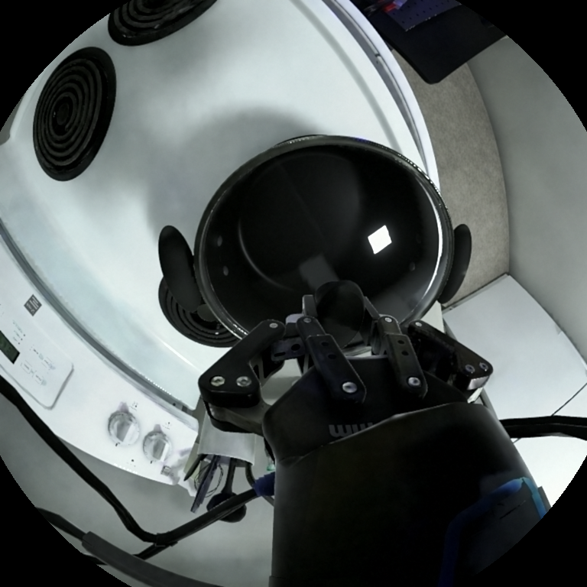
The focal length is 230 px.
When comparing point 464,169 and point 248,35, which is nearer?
point 248,35

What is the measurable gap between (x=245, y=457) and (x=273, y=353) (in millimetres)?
391

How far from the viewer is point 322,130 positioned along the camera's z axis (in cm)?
22.4

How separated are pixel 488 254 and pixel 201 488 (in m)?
2.040

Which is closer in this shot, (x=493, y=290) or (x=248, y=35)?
(x=248, y=35)

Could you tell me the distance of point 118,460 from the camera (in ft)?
0.738

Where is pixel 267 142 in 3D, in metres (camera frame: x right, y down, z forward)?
(-0.031, -0.179, 0.233)

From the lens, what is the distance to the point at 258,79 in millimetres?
184

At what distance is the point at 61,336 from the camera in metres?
0.218

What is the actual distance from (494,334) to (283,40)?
179.8 cm

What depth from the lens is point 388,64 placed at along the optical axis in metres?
0.197

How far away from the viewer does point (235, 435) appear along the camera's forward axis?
0.391 meters

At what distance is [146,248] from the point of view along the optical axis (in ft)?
1.009

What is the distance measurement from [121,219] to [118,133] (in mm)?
135

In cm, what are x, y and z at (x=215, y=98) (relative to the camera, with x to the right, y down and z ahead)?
(-9.2, -23.1, 19.5)

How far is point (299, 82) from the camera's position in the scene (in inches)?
7.40

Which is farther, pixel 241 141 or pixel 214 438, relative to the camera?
pixel 214 438
